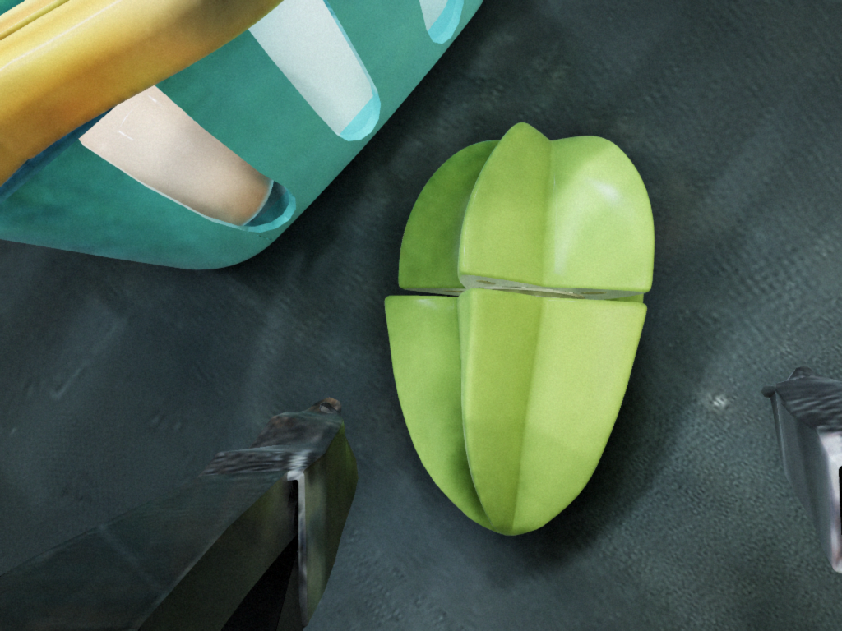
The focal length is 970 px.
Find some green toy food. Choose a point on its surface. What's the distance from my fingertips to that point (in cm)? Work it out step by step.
Where the fingertips would meet: at (549, 404), depth ~ 15.5 cm
Green toy food: at (481, 373), depth ~ 16.6 cm
Forward = object depth - fingertip depth = 16.6 - 15.5 = 1.1 cm
Right of the fingertips ~ -1.0 cm
Down from the fingertips ~ -0.4 cm
Total distance = sqrt(forward**2 + right**2 + down**2) = sqrt(1.1**2 + (-1.0)**2 + (-0.4)**2) = 1.5 cm
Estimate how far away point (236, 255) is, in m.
0.219
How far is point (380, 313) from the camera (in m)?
0.219
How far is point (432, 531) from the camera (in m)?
0.203
